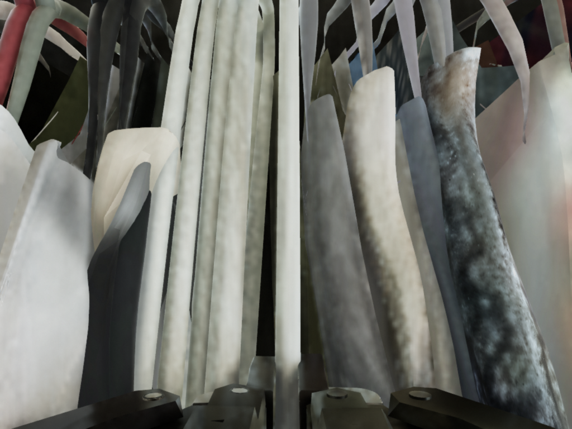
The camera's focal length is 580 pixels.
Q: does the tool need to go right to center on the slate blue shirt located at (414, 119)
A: Yes.
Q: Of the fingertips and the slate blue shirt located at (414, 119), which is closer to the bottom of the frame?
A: The fingertips.
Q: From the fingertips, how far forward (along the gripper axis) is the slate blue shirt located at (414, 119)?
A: 3.9 cm.
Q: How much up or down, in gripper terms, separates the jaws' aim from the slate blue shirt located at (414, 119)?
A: 8.6 cm up.
